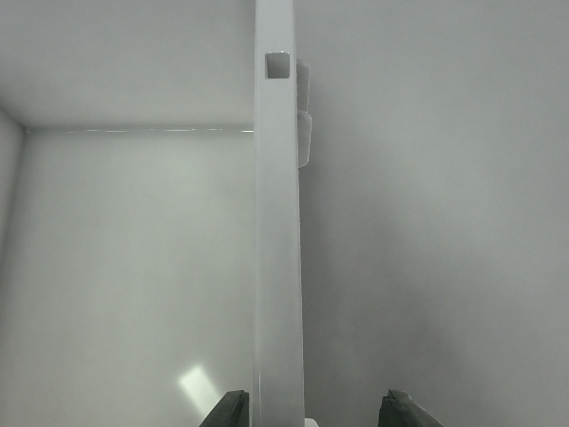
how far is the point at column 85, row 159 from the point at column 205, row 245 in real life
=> Approx. 6.1 centimeters
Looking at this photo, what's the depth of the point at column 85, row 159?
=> Approx. 18.7 centimeters
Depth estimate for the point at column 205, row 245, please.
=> Approx. 17.6 centimeters
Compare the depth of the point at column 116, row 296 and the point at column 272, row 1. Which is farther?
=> The point at column 116, row 296
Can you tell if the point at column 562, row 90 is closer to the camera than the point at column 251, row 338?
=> No
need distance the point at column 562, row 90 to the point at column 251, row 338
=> Approx. 16.4 centimeters
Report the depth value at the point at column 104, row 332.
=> Approx. 16.7 centimeters
